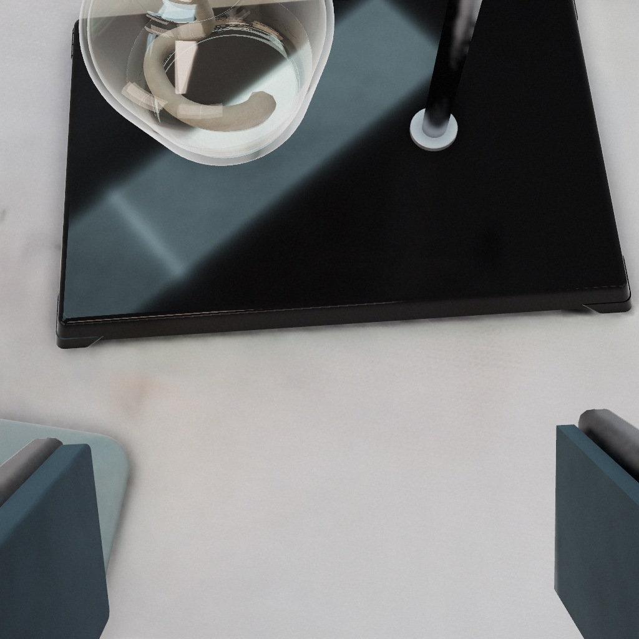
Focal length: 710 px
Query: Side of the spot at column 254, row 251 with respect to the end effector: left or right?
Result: left
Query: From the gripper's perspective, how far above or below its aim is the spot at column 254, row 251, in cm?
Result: up: 1.6cm
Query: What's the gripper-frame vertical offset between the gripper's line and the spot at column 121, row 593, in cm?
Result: down: 8.7cm
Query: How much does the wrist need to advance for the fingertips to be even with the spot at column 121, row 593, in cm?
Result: 12.5cm
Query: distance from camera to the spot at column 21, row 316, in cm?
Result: 24.7cm
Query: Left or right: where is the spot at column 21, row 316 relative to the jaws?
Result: left
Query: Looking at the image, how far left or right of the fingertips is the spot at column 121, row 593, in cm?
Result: left: 6.1cm
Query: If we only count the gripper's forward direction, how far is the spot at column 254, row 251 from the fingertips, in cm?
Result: 16.1cm
